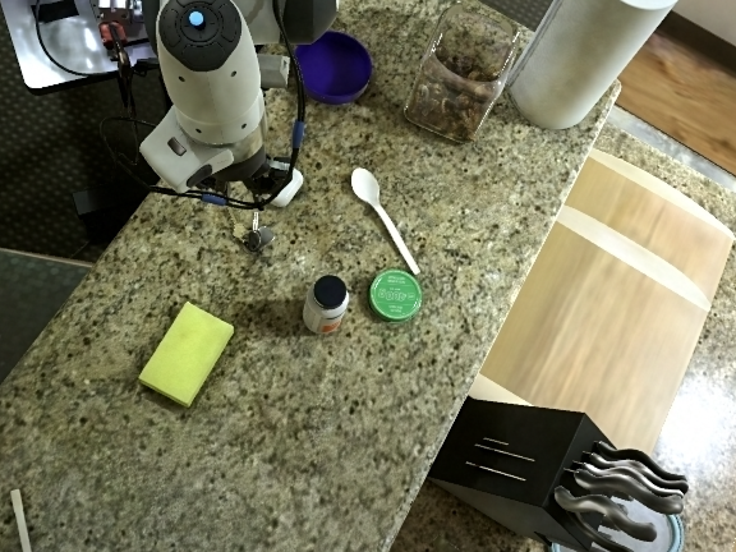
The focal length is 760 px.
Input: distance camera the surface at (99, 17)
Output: Approx. 135.5 cm.
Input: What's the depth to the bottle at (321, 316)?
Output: Approx. 92.1 cm.
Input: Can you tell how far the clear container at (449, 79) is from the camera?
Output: Approx. 100.2 cm.
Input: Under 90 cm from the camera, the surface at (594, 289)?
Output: Nope.
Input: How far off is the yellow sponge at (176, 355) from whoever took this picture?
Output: Approx. 93.4 cm.
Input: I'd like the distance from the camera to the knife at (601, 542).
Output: Approx. 84.2 cm.
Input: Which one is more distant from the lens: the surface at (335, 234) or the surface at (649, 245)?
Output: The surface at (649, 245).
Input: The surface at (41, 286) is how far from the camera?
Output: Approx. 129.0 cm.
